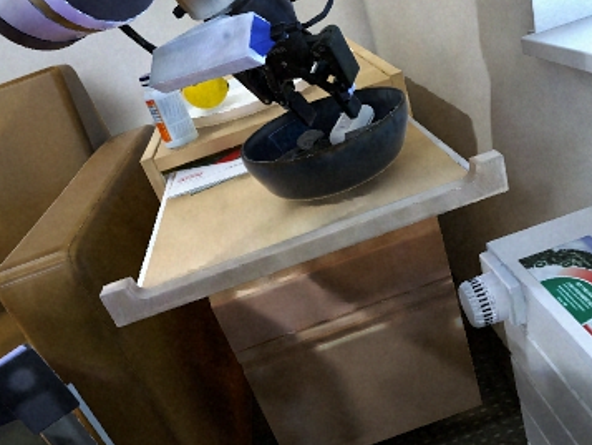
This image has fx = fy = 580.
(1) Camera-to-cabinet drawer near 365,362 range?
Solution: That's 99.1 cm.
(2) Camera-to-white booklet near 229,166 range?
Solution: That's 79.8 cm.
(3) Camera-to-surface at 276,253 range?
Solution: That's 52.8 cm.
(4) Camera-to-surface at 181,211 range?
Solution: That's 71.6 cm.
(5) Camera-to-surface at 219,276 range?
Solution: That's 53.1 cm.
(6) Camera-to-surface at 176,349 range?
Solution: That's 95.8 cm.
